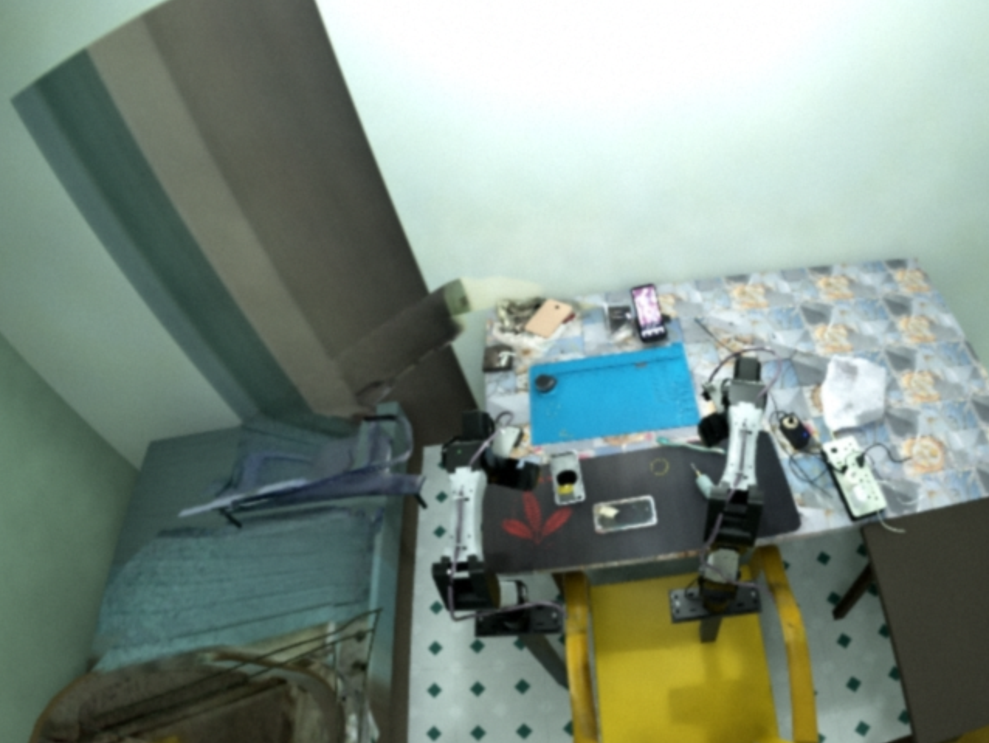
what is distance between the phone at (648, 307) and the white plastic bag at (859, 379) 2 ft
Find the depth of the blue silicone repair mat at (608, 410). 6 ft
